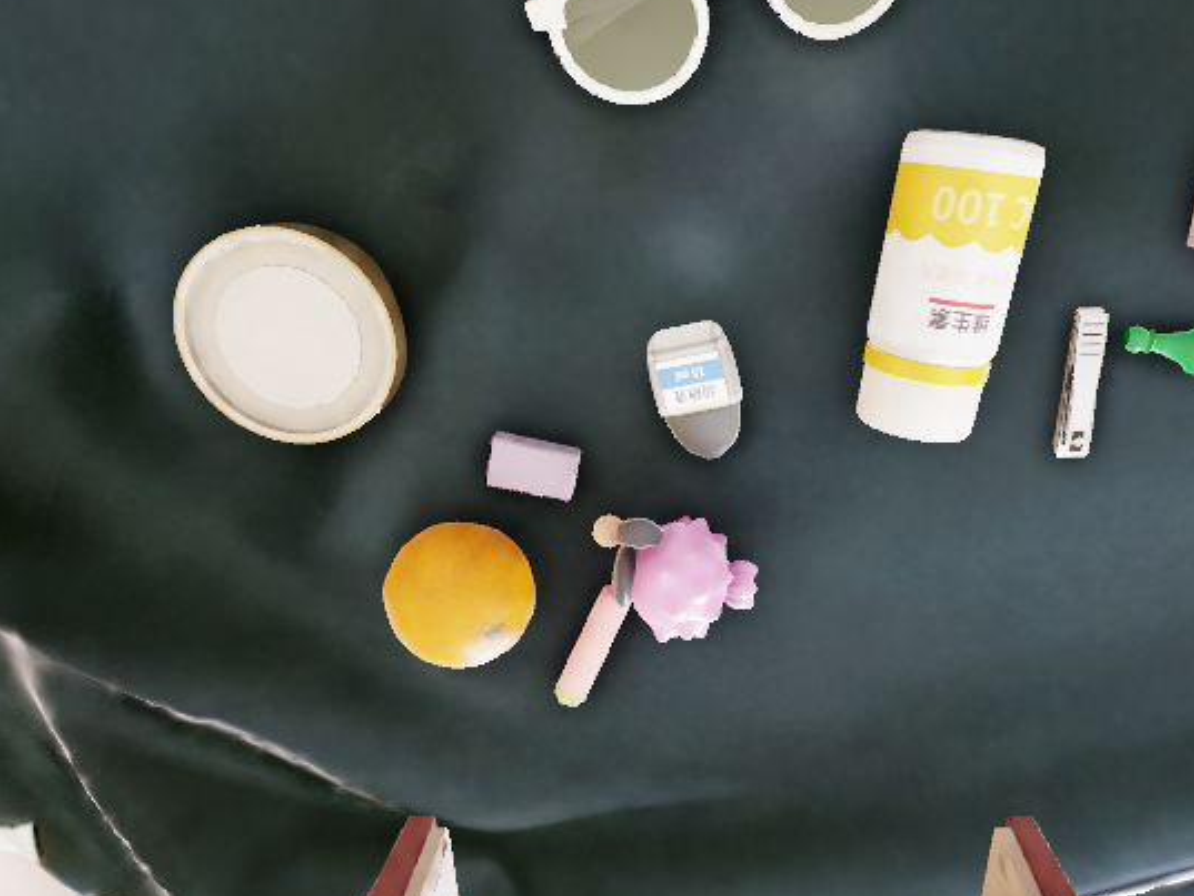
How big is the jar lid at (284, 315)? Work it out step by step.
Actual size ≈ 7.2 cm
Opposite edges: (255, 227), (326, 440)
Size in the image = √((326 − 255)² + (440 − 227)²) = 225 px
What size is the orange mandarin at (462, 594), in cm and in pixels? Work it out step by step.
Actual size ≈ 5.2 cm
Opposite edges: (382, 594), (535, 594)
Size in the image = 535 − 382 = 153 px
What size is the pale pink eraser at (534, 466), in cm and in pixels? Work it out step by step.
Actual size ≈ 3.2 cm
Opposite edges: (489, 457), (575, 475)
Size in the image = √((575 − 489)² + (475 − 457)²) = 88 px
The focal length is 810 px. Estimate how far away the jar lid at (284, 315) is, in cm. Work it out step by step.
Distance = focal length × actual size / size in the image = 810 × 7.2 / 225 = 25.9 cm
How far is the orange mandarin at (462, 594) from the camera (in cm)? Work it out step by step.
Distance = focal length × actual size / size in the image = 810 × 5.2 / 153 = 27.5 cm
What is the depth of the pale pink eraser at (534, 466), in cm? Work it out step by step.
Distance = focal length × actual size / size in the image = 810 × 3.2 / 88 = 29.5 cm
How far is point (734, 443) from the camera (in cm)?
30.3
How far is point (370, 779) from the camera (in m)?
0.335
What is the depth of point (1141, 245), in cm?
27.7
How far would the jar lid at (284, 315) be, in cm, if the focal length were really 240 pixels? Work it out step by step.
Distance = focal length × actual size / size in the image = 240 × 7.2 / 225 = 7.7 cm
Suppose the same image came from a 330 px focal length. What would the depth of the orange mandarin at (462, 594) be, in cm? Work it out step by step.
Distance = focal length × actual size / size in the image = 330 × 5.2 / 153 = 11.2 cm
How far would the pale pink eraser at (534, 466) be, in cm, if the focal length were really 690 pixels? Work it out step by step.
Distance = focal length × actual size / size in the image = 690 × 3.2 / 88 = 25.1 cm
